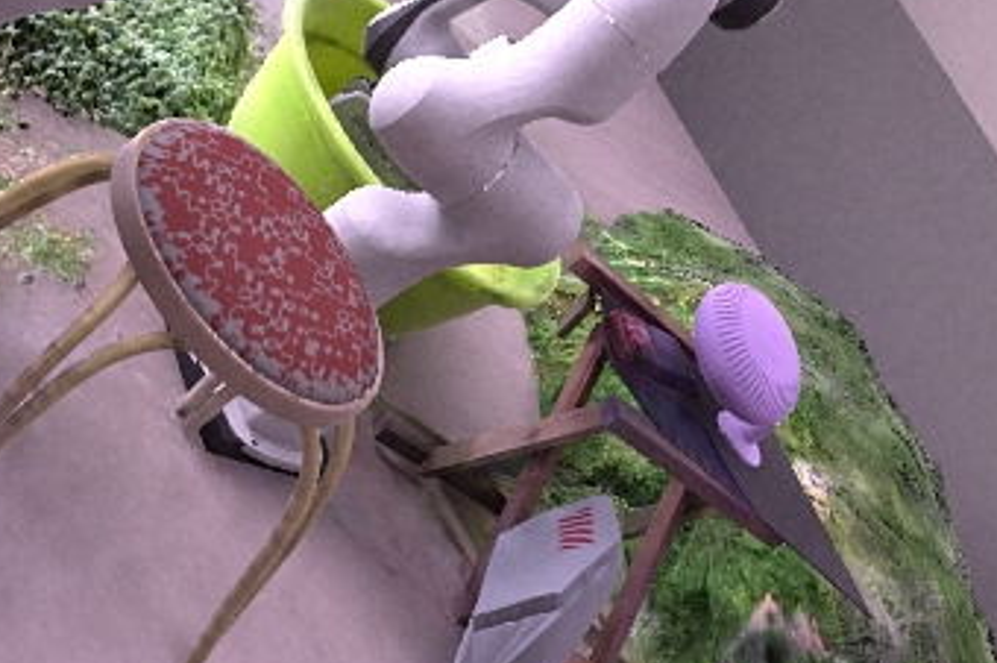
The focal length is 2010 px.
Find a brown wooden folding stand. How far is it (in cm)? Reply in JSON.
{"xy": [444, 464], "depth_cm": 228.1}
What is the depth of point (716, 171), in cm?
405.1
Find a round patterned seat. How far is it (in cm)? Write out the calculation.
Location: (268, 312)
Edges: (157, 135), (363, 393)
Size in the image = √((363 - 157)² + (393 - 135)²) = 330 px
Physical size ≈ 27.5 cm
Depth = focal length × physical size / size in the image = 2010 × 27.5 / 330 = 167.5 cm
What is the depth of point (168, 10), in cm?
237.4
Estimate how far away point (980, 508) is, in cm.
382.3
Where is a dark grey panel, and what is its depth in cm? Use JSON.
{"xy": [796, 520], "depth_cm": 225.5}
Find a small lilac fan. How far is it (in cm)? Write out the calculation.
Location: (734, 324)
Edges: (723, 284), (772, 430)
Size in the image = √((772 - 723)² + (430 - 284)²) = 154 px
Physical size ≈ 16.7 cm
Depth = focal length × physical size / size in the image = 2010 × 16.7 / 154 = 218.0 cm
